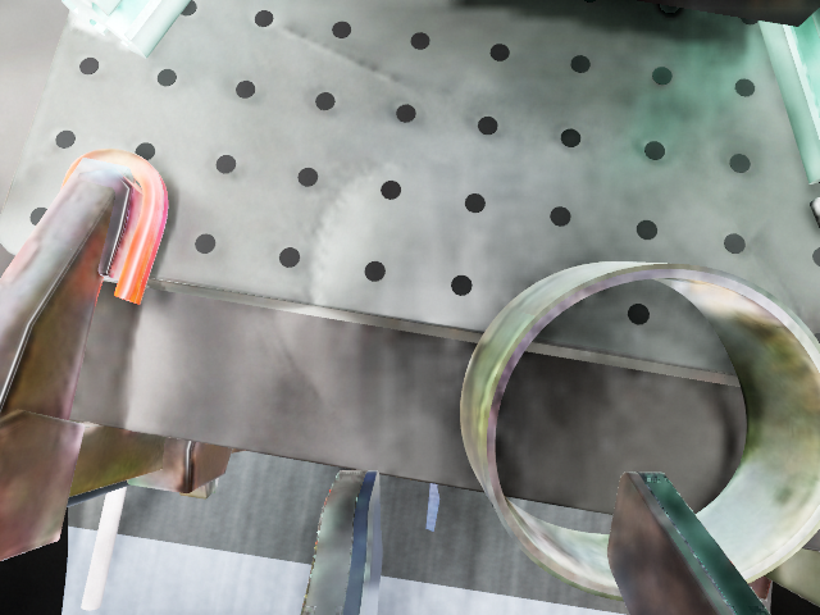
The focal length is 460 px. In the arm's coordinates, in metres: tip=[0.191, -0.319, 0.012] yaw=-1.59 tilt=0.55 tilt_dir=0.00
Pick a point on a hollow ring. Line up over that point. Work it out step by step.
Hollow ring: at (757, 514)
Spot straight below the gripper: (463, 457)
Gap right in the image ~ 0.072 m
Gap up in the image ~ -0.012 m
Image right, in the arm's axes = (cos(yaw), sin(yaw)) = (cos(-1.59), sin(-1.59)) = (-0.019, -1.000)
Image up, in the arm's axes = (-sin(yaw), cos(yaw)) = (1.000, -0.019)
Move = gap right * image right + gap up * image up = 0.072 * (-0.019, -1.000) + (-0.012) * (1.000, -0.019) = (-0.013, -0.072) m
Target = tip + move = (0.191, -0.319) + (-0.013, -0.072) = (0.178, -0.391) m
Length of the move = sqrt((-0.013)**2 + (-0.072)**2) = 0.073 m
Lined up before the move (within 0.02 m)? 0.073 >= 0.02, so no
